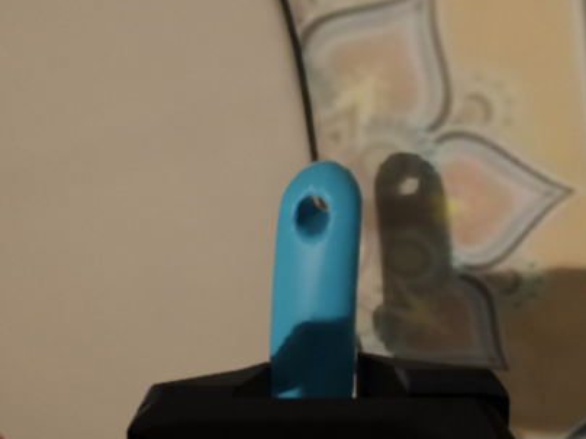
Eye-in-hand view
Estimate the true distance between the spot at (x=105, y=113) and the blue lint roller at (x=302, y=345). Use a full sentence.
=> Measured point to point, the spot at (x=105, y=113) and the blue lint roller at (x=302, y=345) are 0.132 meters apart.
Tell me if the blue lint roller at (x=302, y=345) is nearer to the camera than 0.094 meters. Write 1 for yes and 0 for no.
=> 0
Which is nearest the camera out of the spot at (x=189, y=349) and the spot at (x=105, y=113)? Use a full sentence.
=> Out of the spot at (x=189, y=349) and the spot at (x=105, y=113), closest to the camera is the spot at (x=105, y=113).
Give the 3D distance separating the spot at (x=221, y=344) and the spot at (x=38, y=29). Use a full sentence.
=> The estimated distance from the spot at (x=38, y=29) to the spot at (x=221, y=344) is 0.161 meters.
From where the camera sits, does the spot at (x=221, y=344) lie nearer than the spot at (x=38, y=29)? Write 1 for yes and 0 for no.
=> 0
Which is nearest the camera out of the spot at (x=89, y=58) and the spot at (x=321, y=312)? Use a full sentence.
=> Between the spot at (x=89, y=58) and the spot at (x=321, y=312), the one that comes first in depth is the spot at (x=321, y=312).
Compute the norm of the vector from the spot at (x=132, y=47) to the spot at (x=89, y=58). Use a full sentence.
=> The estimated distance from the spot at (x=89, y=58) to the spot at (x=132, y=47) is 0.021 meters.
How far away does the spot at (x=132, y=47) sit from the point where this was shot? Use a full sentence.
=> The picture puts the spot at (x=132, y=47) at a depth of 0.223 meters.
